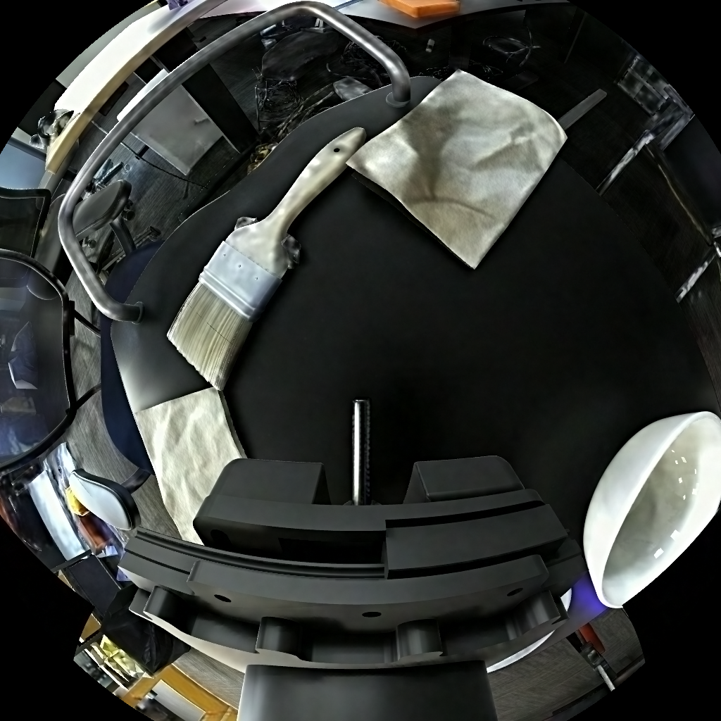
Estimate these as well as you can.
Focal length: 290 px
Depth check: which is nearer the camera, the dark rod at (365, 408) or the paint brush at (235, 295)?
The dark rod
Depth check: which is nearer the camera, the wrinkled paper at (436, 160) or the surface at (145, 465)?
The wrinkled paper at (436, 160)
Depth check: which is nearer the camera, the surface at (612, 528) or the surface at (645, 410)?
The surface at (612, 528)
